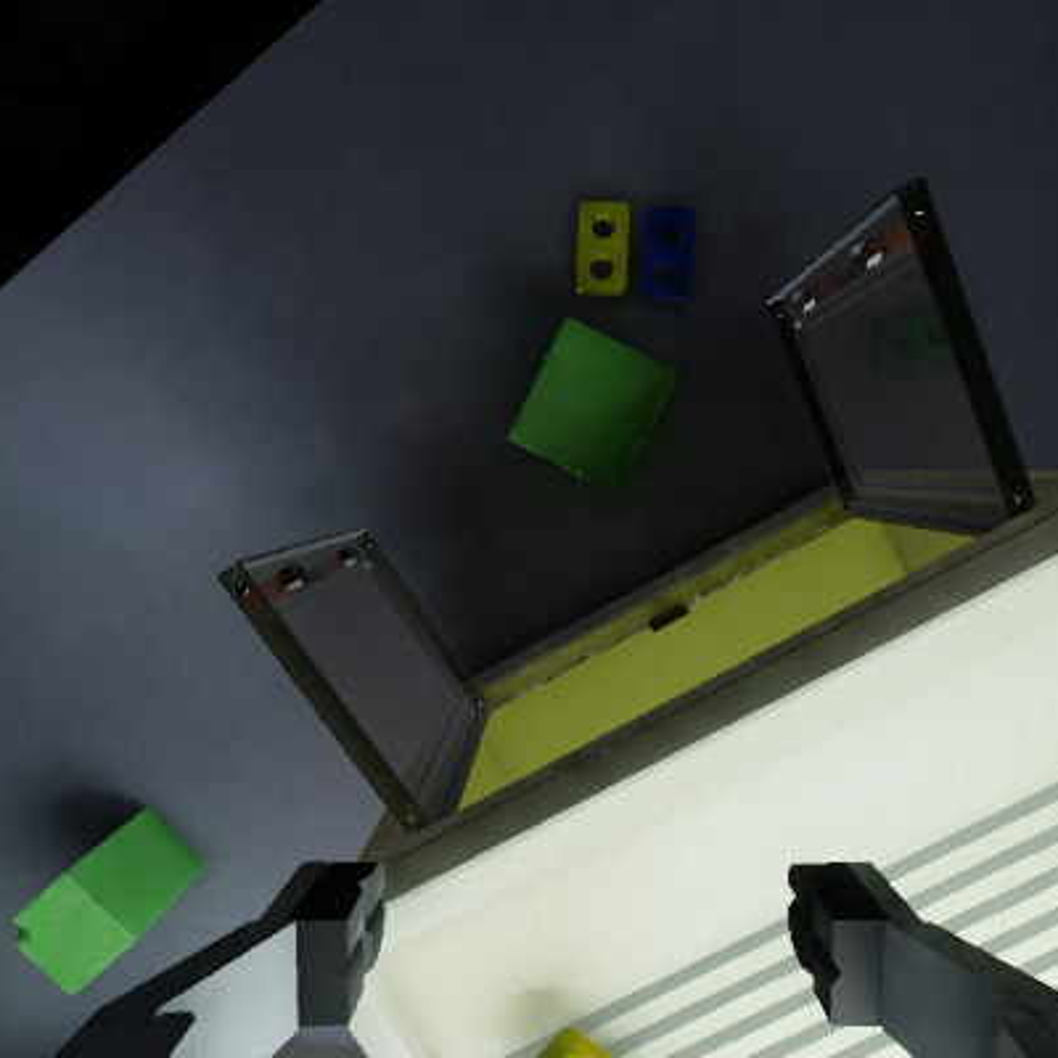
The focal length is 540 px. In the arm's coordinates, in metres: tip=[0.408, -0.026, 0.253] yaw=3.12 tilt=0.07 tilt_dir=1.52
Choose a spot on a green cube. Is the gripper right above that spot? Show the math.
Green cube: pixel (585, 390)
Spot straight below the gripper: (575, 616)
Gap right in the image ≈ 0.003 m
Gap up in the image ≈ 0.117 m
Image right, in the arm's axes = (cos(yaw), sin(yaw)) = (cos(3.12), sin(3.12)) = (-1.000, 0.022)
Image up, in the arm's axes = (-sin(yaw), cos(yaw)) = (-0.022, -1.000)
Move = gap right × image right + gap up × image up = 0.003 × (-1.000, 0.022) + 0.117 × (-0.022, -1.000) = (-0.006, -0.117) m
New position = tip + move = (0.408, -0.026) + (-0.006, -0.117) = (0.402, -0.143) m
Distance to move = √((-0.006)² + (-0.117)²) = 0.117 m
Lined up (within 0.02 m)? 0.117 ≥ 0.02, so no
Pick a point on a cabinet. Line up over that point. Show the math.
Cabinet: pixel (950, 495)
Spot straight below the gripper: (575, 616)
Gap right in the image ≈ 0.134 m
Gap up in the image ≈ 0.073 m
Image right, in the arm's axes = (cos(yaw), sin(yaw)) = (cos(3.12), sin(3.12)) = (-1.000, 0.022)
Image up, in the arm's axes = (-sin(yaw), cos(yaw)) = (-0.022, -1.000)
Move = gap right × image right + gap up × image up = 0.134 × (-1.000, 0.022) + 0.073 × (-0.022, -1.000) = (-0.136, -0.070) m
New position = tip + move = (0.408, -0.026) + (-0.136, -0.070) = (0.272, -0.096) m
Distance to move = √((-0.136)² + (-0.070)²) = 0.153 m
Lined up already (within 0.02 m)? 0.153 ≥ 0.02, so no
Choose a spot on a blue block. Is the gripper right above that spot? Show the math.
Blue block: pixel (657, 255)
Spot straight below the gripper: (575, 616)
Gap right in the image ≈ 0.042 m
Gap up in the image ≈ 0.194 m
Image right, in the arm's axes = (cos(yaw), sin(yaw)) = (cos(3.12), sin(3.12)) = (-1.000, 0.022)
Image up, in the arm's axes = (-sin(yaw), cos(yaw)) = (-0.022, -1.000)
Move = gap right × image right + gap up × image up = 0.042 × (-1.000, 0.022) + 0.194 × (-0.022, -1.000) = (-0.046, -0.193) m
New position = tip + move = (0.408, -0.026) + (-0.046, -0.193) = (0.362, -0.219) m
Distance to move = √((-0.046)² + (-0.193)²) = 0.198 m
Lined up (within 0.02 m)? 0.198 ≥ 0.02, so no
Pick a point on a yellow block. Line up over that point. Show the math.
Yellow block: pixel (614, 247)
Spot straight below the gripper: (575, 616)
Gap right in the image ≈ 0.021 m
Gap up in the image ≈ 0.197 m
Image right, in the arm's axes = (cos(yaw), sin(yaw)) = (cos(3.12), sin(3.12)) = (-1.000, 0.022)
Image up, in the arm's axes = (-sin(yaw), cos(yaw)) = (-0.022, -1.000)
Move = gap right × image right + gap up × image up = 0.021 × (-1.000, 0.022) + 0.197 × (-0.022, -1.000) = (-0.025, -0.197) m
New position = tip + move = (0.408, -0.026) + (-0.025, -0.197) = (0.383, -0.223) m
Distance to move = √((-0.025)² + (-0.197)²) = 0.199 m
Lined up already (within 0.02 m)? 0.199 ≥ 0.02, so no
